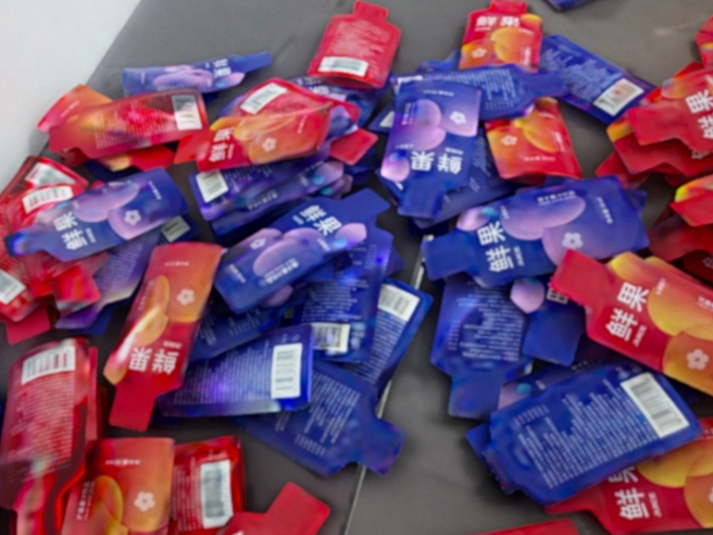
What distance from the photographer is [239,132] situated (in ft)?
1.808

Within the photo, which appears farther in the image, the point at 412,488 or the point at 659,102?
the point at 659,102

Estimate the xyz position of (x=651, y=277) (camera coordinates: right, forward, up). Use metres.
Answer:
(0.190, 0.456, -0.007)

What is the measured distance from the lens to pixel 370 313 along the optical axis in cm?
48.1

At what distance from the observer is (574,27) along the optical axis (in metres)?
0.656

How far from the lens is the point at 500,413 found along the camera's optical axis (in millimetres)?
434

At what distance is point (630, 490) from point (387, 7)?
1.660ft

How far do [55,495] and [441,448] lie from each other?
0.245 metres

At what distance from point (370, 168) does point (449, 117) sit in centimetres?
7.2

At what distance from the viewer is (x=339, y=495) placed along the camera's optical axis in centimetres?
42.8

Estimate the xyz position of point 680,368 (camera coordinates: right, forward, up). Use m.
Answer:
(0.199, 0.433, -0.063)

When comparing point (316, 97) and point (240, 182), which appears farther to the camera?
point (316, 97)

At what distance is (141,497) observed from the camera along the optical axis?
1.321 ft

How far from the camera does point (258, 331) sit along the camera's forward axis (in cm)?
46.9

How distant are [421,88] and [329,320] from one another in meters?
0.218

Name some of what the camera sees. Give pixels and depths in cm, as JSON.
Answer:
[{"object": "heaped blue sachet", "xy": [529, 239], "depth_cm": 47.7}]

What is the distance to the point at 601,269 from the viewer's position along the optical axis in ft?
1.499

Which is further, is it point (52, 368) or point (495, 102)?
point (495, 102)
